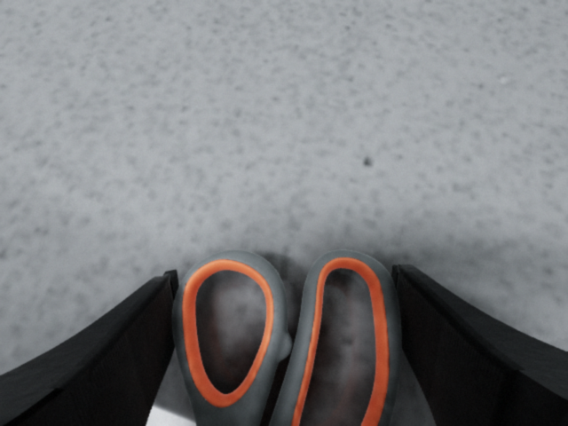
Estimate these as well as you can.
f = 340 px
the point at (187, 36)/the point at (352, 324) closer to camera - The point at (352, 324)
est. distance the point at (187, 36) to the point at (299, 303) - 15 centimeters
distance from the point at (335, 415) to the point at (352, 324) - 3 centimeters
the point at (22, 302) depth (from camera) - 14 centimeters
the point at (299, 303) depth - 14 centimeters
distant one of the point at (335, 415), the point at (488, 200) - The point at (488, 200)
